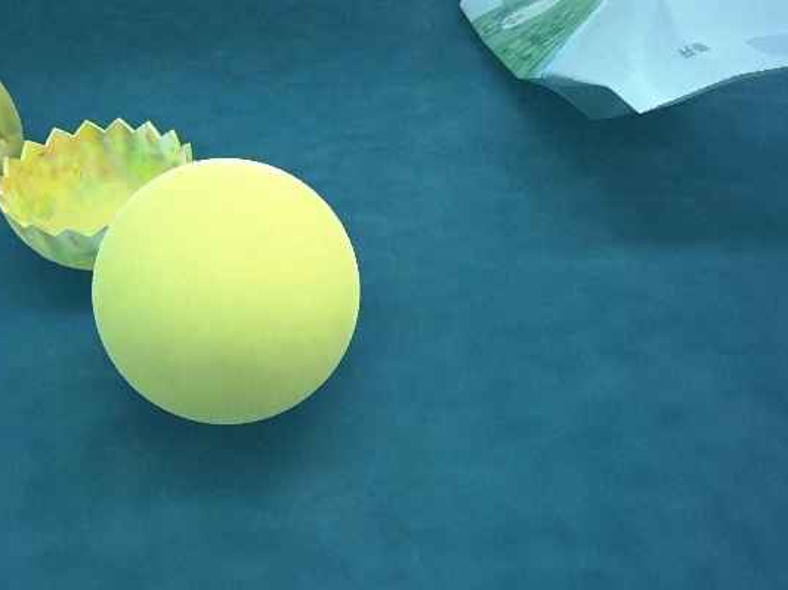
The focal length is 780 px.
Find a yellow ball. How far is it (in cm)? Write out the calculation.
Location: (247, 246)
Endpoints: (91, 291), (359, 291)
Apparent size = 359 - 91 = 268 px
Actual size ~ 4.7 cm
Depth = focal length * actual size / apparent size = 780 * 4.7 / 268 = 13.7 cm
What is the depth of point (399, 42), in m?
0.294
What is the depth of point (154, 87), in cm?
26.8
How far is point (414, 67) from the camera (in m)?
0.278
